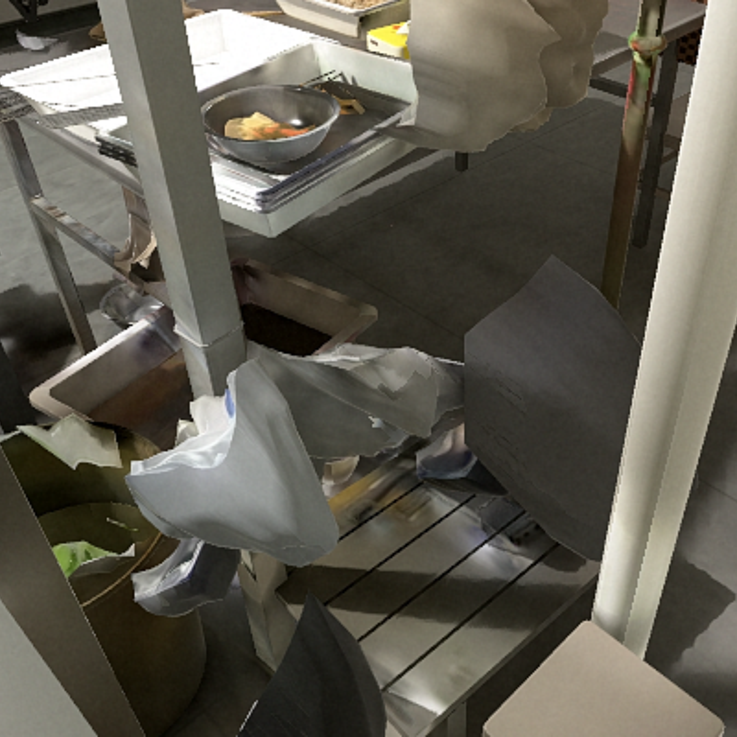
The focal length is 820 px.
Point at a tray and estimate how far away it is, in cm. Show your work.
Pixel: (113, 374)
Endpoints: (95, 348), (121, 388)
Span in pixels = √((121 − 95)² + (388 − 348)²) = 48 px
Physical span ≈ 8.0 cm
Depth = focal length × physical span ÷ span in pixels = 820 × 8.0 ÷ 48 = 136.7 cm
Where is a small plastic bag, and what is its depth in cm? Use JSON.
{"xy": [163, 588], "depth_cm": 77.6}
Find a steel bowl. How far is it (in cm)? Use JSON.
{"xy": [295, 105], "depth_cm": 107.7}
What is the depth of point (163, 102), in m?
0.62
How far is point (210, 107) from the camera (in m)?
1.03
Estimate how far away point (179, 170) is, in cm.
65.5
